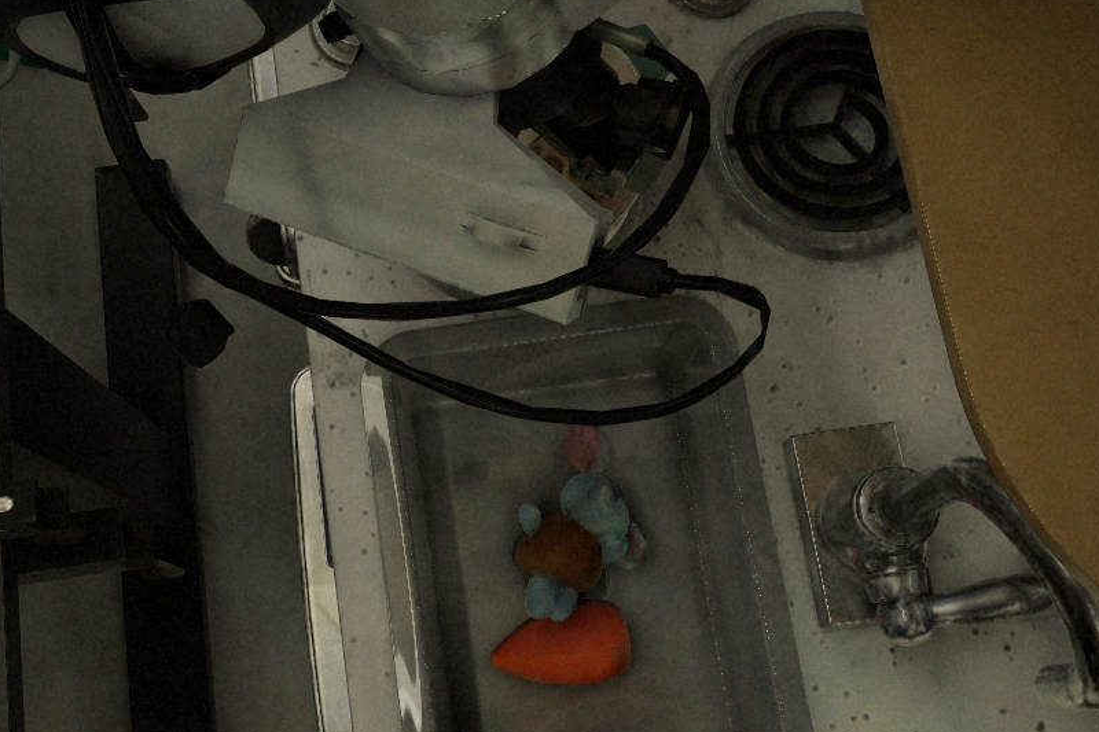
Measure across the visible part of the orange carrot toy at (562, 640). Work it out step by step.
Actual size ≈ 6.5 cm
Opposite edges: (503, 640), (630, 640)
Size in pixels = 630 − 503 = 127 px
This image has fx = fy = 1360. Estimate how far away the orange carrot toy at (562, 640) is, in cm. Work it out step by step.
Distance from the camera = focal length × actual size ÷ size in pixels = 1360 × 6.5 ÷ 127 = 69.6 cm
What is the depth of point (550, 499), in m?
0.724
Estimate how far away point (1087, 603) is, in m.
0.450
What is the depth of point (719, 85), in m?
0.699
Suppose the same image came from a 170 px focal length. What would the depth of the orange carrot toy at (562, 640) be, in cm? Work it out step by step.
Distance from the camera = focal length × actual size ÷ size in pixels = 170 × 6.5 ÷ 127 = 8.7 cm
